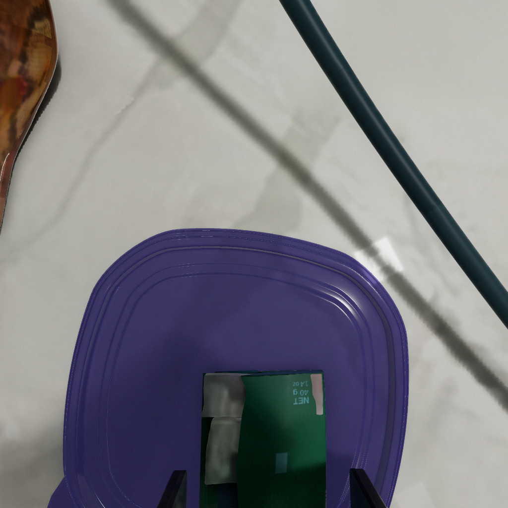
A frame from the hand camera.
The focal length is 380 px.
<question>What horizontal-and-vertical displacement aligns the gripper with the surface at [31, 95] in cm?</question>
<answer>Left 12.3 centimetres, then up 19.0 centimetres.</answer>
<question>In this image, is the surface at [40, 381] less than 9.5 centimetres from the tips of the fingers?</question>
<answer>No.</answer>
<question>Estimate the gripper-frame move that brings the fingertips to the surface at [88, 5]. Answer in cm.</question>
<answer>Left 9.9 centimetres, then up 24.7 centimetres, then forward 1.7 centimetres.</answer>
